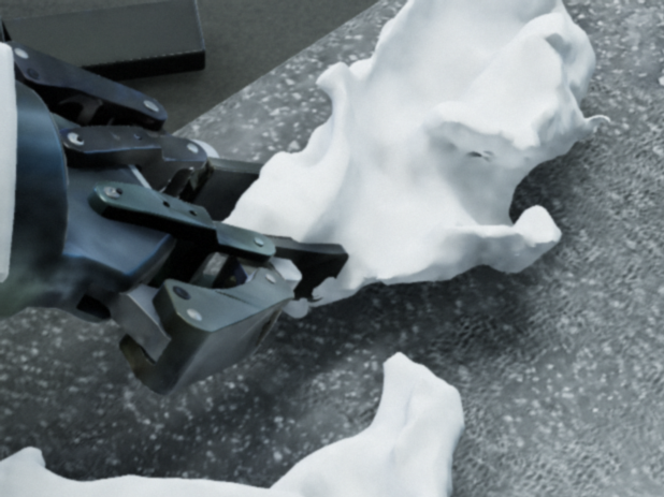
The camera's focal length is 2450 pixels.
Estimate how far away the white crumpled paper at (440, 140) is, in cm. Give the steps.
Actual size ≈ 11.4 cm
Endpoints: (259, 178), (581, 111)
Apparent size = √((581 - 259)² + (178 - 111)²) = 329 px
Depth = focal length × actual size / apparent size = 2450 × 11.4 / 329 = 84.9 cm
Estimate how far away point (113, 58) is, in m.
2.071
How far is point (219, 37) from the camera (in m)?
2.150
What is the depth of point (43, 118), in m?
0.703
